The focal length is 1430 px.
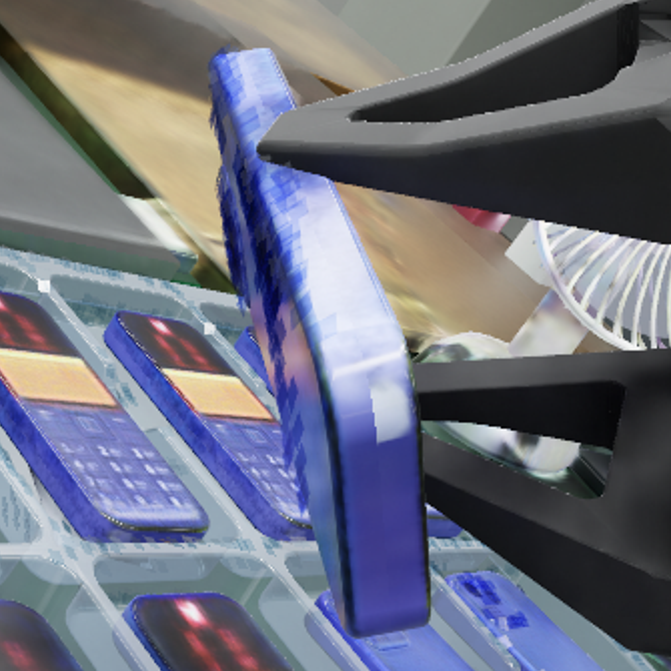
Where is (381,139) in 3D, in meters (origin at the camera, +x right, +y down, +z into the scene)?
(0.007, -0.031, 0.224)

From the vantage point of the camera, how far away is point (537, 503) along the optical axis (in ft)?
0.79

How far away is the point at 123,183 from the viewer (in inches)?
29.08

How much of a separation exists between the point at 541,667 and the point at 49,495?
198 mm

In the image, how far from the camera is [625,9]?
0.23 m

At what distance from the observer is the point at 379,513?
0.637 feet

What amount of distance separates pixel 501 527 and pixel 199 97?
755mm

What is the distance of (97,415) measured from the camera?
1.572ft

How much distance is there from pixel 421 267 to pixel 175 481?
48.1 centimetres

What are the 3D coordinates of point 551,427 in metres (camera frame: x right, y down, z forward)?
(0.041, 0.018, 0.277)

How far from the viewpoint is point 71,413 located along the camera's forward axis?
0.47 metres

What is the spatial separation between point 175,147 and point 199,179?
0.04 m

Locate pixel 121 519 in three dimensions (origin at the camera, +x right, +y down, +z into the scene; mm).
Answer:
(-65, 56, 431)

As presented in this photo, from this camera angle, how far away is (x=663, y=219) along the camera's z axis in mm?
196

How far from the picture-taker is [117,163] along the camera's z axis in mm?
744

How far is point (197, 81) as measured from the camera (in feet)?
3.28
